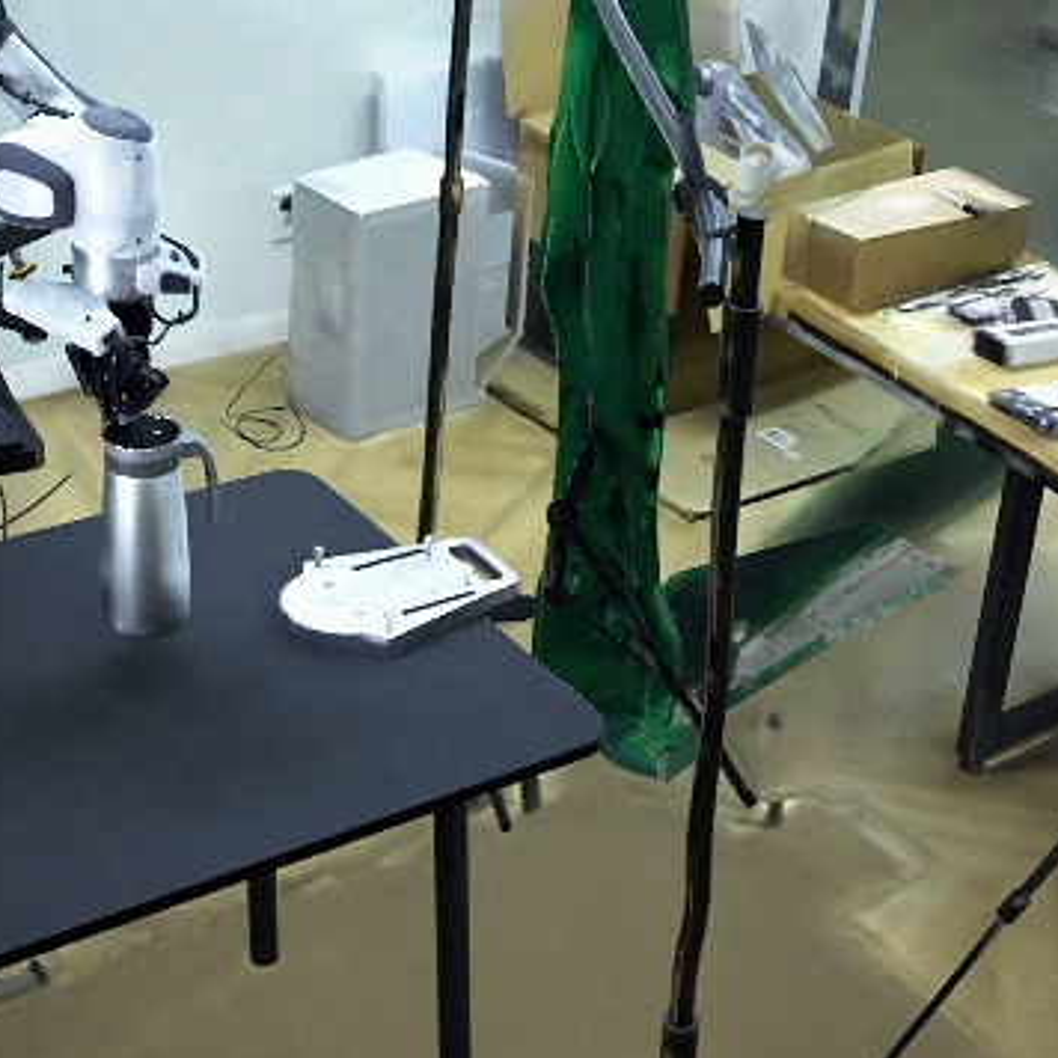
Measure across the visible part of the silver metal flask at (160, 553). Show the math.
Actual size ≈ 24.0 cm
Endpoints: (160, 413), (160, 635)
Apparent size = 635 − 413 = 222 px
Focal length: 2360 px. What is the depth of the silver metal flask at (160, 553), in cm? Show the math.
Depth = focal length × actual size / apparent size = 2360 × 24.0 / 222 = 255.1 cm
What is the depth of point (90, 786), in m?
2.382
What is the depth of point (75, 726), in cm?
246.8
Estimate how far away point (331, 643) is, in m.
2.633
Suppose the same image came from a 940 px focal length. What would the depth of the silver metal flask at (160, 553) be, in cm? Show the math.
Depth = focal length × actual size / apparent size = 940 × 24.0 / 222 = 101.6 cm
